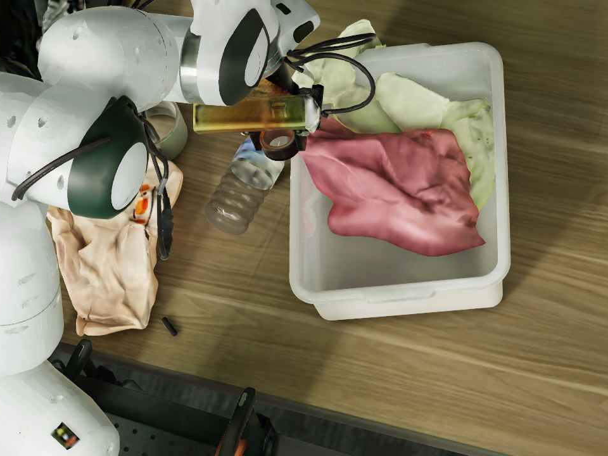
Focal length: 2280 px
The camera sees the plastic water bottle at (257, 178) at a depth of 2.9 meters.
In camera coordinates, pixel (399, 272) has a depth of 2.8 meters.
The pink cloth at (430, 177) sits 2.8 meters from the camera.
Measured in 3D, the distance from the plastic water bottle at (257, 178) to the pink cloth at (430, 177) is 0.2 meters.
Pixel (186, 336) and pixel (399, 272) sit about 0.3 meters from each other.
